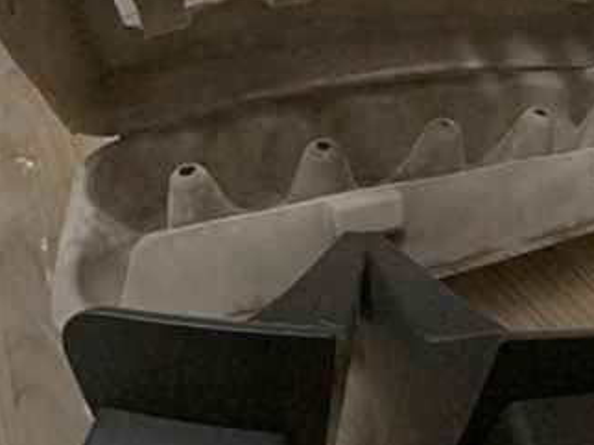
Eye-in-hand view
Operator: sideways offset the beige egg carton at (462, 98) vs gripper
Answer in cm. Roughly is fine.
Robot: right: 6
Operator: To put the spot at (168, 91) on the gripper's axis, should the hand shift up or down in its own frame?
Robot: up
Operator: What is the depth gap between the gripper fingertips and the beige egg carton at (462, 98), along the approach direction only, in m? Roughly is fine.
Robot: 0.11
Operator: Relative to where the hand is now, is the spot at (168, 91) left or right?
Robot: left
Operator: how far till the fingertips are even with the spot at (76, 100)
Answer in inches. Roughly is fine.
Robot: 2
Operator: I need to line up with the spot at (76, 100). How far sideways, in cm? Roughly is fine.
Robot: left: 11
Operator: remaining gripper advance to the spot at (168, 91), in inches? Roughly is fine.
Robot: 3
